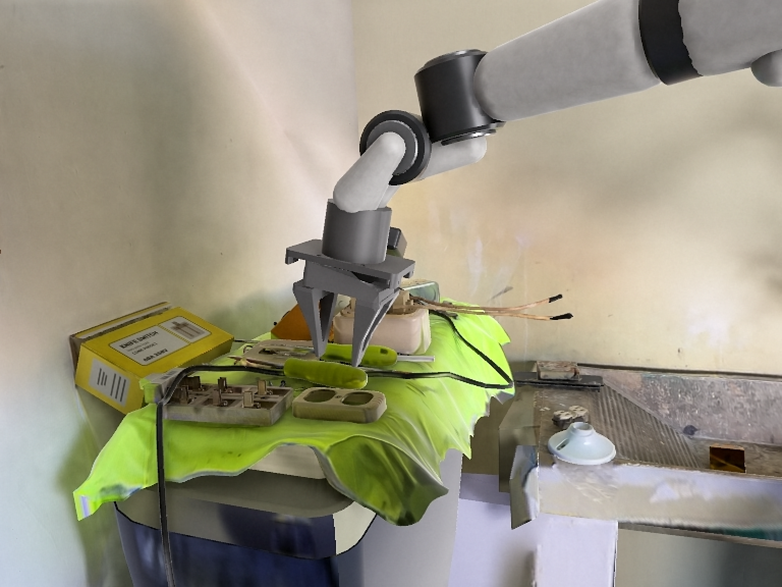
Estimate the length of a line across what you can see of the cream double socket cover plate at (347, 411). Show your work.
True span: about 8.8 cm
Opposite edges: (292, 402), (385, 408)
Span in the image = sqrt((385 - 292)^2 + (408 - 402)^2) = 93 px
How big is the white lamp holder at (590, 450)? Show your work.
True span: about 10.2 cm
Opposite edges: (547, 443), (611, 443)
Span in the image = 611 - 547 = 64 px
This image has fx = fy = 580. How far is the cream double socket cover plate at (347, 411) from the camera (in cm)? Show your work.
Depth = focal length * true span / span in the image = 580 * 8.8 / 93 = 54.9 cm
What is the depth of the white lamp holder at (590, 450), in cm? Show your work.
Depth = focal length * true span / span in the image = 580 * 10.2 / 64 = 92.4 cm
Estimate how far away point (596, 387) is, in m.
1.20
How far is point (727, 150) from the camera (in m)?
1.19
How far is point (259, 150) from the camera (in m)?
1.00
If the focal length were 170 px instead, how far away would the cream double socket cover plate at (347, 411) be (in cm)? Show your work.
Depth = focal length * true span / span in the image = 170 * 8.8 / 93 = 16.1 cm
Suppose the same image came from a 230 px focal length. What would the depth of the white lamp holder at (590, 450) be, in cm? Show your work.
Depth = focal length * true span / span in the image = 230 * 10.2 / 64 = 36.7 cm
